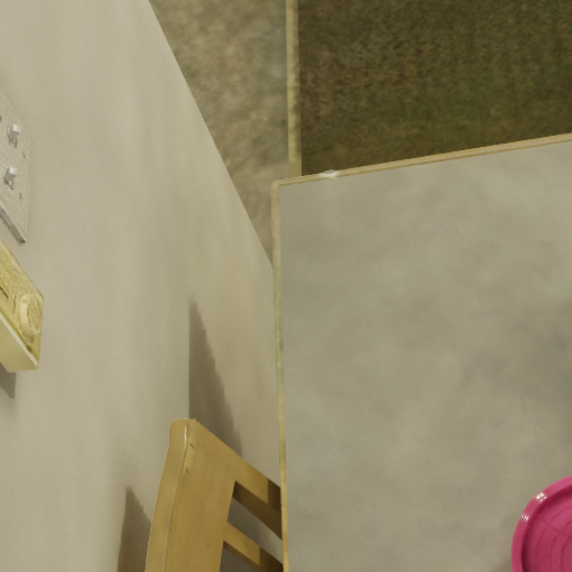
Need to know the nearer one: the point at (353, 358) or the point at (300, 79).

the point at (353, 358)

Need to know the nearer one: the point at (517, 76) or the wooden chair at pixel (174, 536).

the wooden chair at pixel (174, 536)

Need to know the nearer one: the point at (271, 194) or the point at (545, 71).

the point at (271, 194)

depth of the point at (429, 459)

179 centimetres

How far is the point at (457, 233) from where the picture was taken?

191 centimetres

